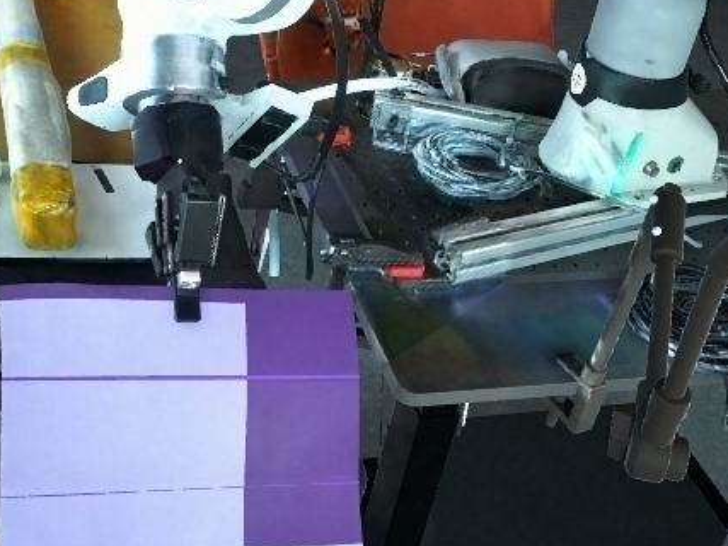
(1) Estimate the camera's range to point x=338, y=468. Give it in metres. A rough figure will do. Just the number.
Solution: 1.0
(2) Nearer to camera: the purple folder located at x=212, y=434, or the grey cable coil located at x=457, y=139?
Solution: purple folder
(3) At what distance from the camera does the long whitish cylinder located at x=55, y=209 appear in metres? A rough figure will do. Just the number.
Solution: 1.3
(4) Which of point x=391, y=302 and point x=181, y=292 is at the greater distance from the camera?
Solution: point x=391, y=302
